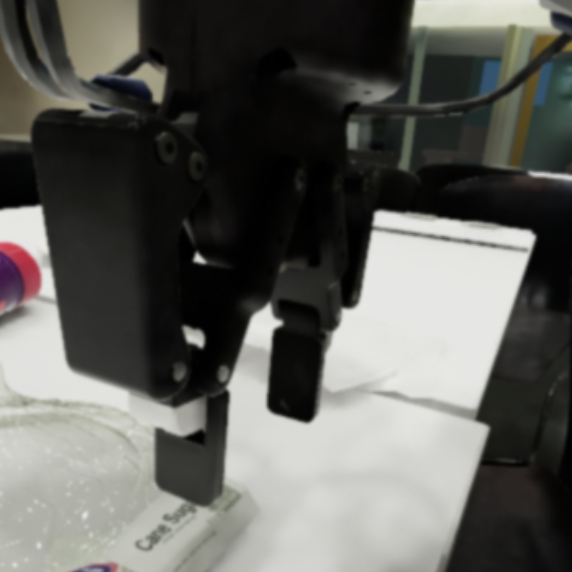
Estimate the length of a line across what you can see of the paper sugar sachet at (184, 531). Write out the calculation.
Actual size: about 3.2 cm
Opposite edges: (154, 503), (215, 560)
Apparent size = sqrt((215 - 154)^2 + (560 - 503)^2) = 83 px
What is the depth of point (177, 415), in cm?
13.1
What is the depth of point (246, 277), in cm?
13.2
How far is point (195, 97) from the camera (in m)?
0.12
